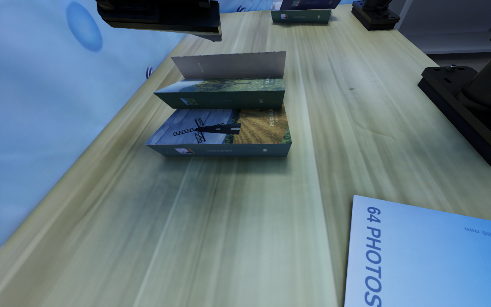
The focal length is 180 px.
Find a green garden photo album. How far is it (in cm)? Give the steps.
Pixel: (237, 92)
Endpoints: (153, 92), (284, 92)
Size in pixels = 284 - 153 = 131 px
True size ~ 17.7 cm
Distance from the camera = focal length * true size / size in pixels = 180 * 17.7 / 131 = 24.3 cm
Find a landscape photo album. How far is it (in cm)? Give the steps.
Pixel: (240, 132)
Endpoints: (148, 139), (289, 128)
Size in pixels = sqrt((289 - 148)**2 + (139 - 128)**2) = 141 px
True size ~ 17.6 cm
Distance from the camera = focal length * true size / size in pixels = 180 * 17.6 / 141 = 22.5 cm
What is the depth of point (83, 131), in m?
0.286
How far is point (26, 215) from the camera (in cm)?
22.6
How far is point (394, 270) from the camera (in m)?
0.144
